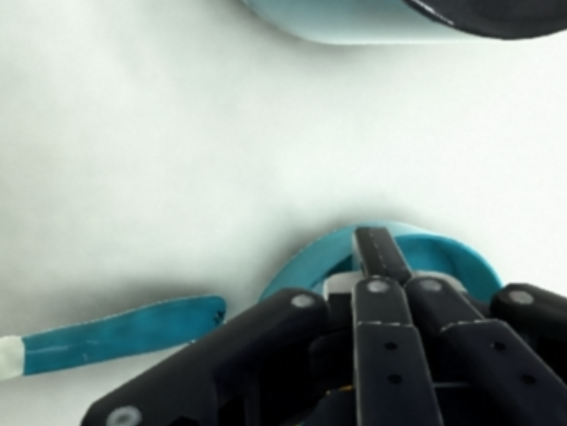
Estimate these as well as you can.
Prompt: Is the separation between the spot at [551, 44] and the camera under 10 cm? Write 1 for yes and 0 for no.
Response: 0

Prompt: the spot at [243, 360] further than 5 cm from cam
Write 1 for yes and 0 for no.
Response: 1

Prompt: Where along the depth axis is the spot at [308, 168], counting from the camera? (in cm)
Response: Somewhere near 20.1 cm.

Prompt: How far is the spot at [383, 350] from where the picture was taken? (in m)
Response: The spot at [383, 350] sits about 0.097 m away.

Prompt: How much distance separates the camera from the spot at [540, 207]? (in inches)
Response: 9.9 in or so.

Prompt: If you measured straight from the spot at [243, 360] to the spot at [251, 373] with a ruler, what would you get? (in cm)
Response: I get 0.5 cm.

